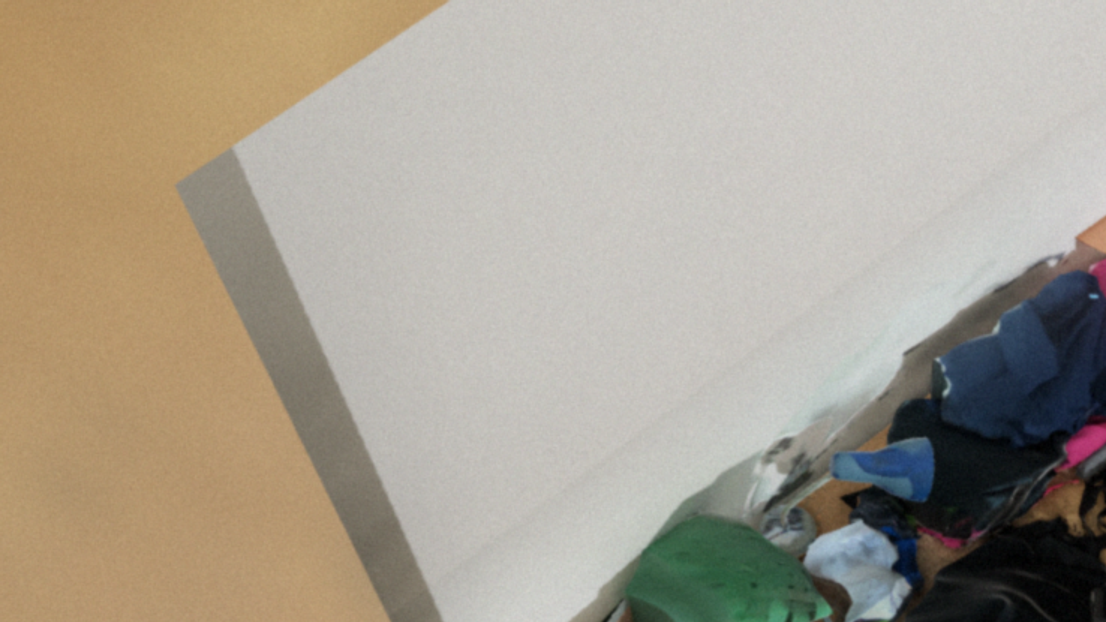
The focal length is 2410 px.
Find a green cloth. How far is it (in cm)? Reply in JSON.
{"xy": [688, 601], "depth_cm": 431.0}
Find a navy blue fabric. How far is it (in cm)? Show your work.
Location: (1052, 340)
Edge pixels: (1002, 315), (1059, 431)
Span in the image = √((1059 − 1002)² + (431 − 315)²) = 129 px
Actual span ≈ 24.2 cm
Depth = focal length × actual span / span in the image = 2410 × 24.2 / 129 = 452.1 cm
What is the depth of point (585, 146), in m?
3.250
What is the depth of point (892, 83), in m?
3.694
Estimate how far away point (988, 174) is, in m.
4.167
